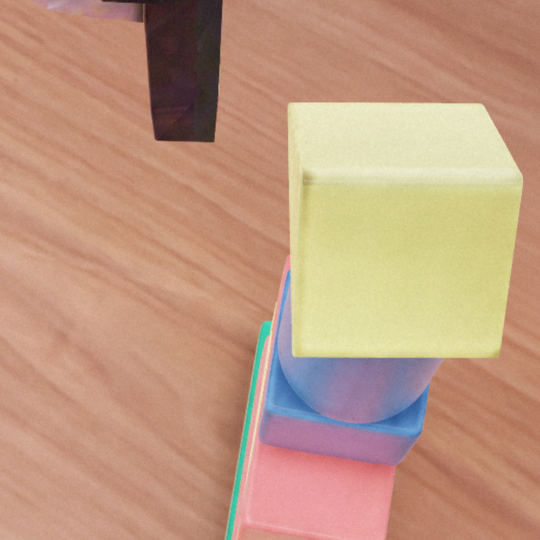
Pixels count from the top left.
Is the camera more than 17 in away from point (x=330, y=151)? Nope
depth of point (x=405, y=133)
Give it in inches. It's 7.7 in away.
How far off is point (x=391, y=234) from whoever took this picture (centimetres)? It's about 18.5 cm away.
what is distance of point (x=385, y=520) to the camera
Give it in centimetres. Its depth is about 27.8 cm.
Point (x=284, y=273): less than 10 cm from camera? Nope
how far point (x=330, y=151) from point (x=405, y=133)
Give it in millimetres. Straight line: 13 mm.
